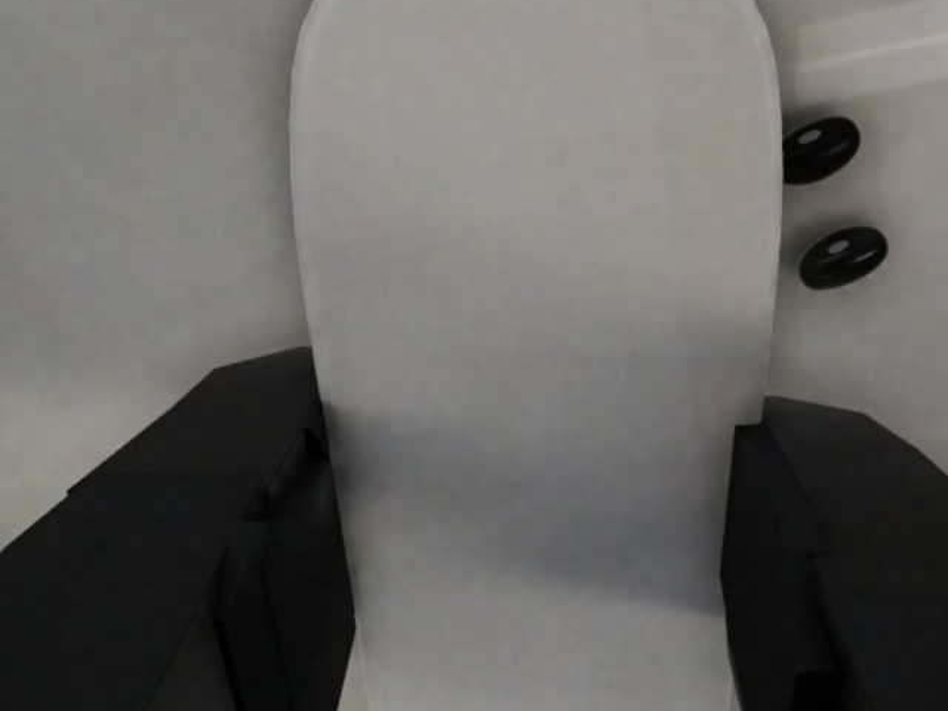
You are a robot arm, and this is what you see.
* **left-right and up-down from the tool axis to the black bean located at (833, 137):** 2.7 cm right / 2.6 cm up
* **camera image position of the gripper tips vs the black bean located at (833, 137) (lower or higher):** lower
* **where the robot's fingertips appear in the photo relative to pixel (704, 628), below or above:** above
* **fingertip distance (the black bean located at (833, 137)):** 4.1 cm
